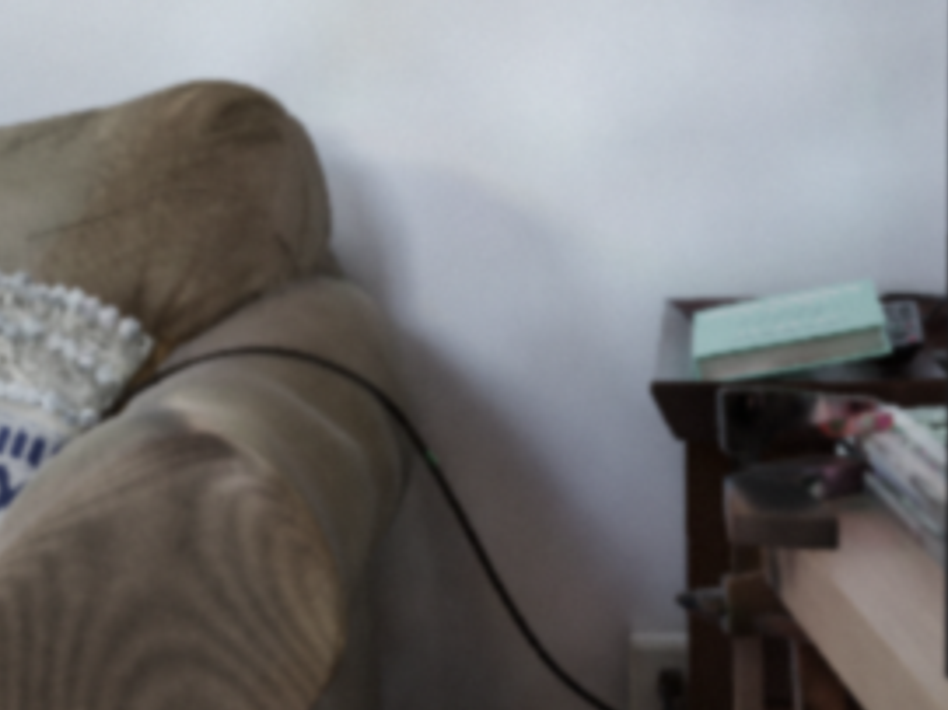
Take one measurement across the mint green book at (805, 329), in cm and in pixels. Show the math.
Physical size ≈ 15.9 cm
Endpoints: (693, 349), (884, 315)
Size in the image = √((884 − 693)² + (349 − 315)²) = 194 px
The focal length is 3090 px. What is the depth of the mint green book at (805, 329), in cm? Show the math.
Depth = focal length × physical size ÷ size in the image = 3090 × 15.9 ÷ 194 = 253.3 cm
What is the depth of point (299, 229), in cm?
264.1
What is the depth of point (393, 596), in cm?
293.2
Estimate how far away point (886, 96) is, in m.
2.772
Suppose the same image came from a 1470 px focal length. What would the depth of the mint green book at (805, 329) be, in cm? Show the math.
Depth = focal length × physical size ÷ size in the image = 1470 × 15.9 ÷ 194 = 120.5 cm
